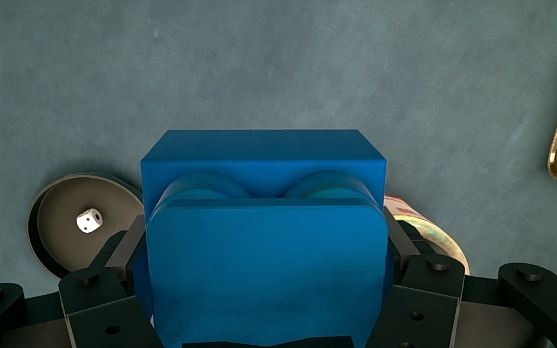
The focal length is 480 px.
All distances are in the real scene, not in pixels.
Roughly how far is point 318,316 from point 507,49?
0.261m

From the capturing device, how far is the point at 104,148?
0.312 meters

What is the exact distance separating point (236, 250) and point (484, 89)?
260mm

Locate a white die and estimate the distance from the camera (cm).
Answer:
(86,225), 30.7 cm

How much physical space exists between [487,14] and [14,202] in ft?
1.085

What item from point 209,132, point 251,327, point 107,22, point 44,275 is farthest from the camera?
point 44,275

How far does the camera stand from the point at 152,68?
11.75 inches

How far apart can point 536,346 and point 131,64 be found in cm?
26.6

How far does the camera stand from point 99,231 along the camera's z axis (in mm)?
321

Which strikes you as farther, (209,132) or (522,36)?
(522,36)

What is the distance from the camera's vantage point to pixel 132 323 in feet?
0.267

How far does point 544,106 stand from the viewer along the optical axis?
31.5 cm

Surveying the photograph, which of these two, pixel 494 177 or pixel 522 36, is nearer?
pixel 522 36

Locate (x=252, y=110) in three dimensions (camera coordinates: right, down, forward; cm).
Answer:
(-1.7, -4.1, 30.9)

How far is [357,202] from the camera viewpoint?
0.106 metres

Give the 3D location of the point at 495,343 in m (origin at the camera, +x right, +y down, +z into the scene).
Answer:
(0.048, 0.037, 0.104)

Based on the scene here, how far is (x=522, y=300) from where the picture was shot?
0.097 metres

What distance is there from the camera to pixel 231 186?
0.381ft
